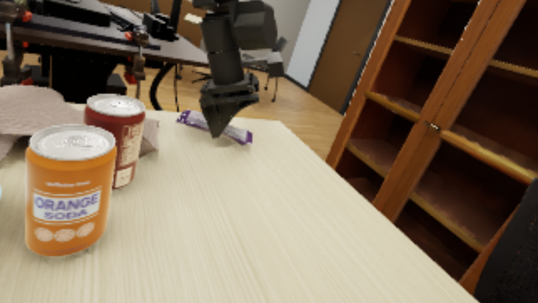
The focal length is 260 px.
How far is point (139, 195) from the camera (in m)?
0.316
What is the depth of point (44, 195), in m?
0.194
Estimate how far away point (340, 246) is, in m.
0.351
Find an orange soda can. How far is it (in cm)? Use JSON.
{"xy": [52, 208], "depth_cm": 19.9}
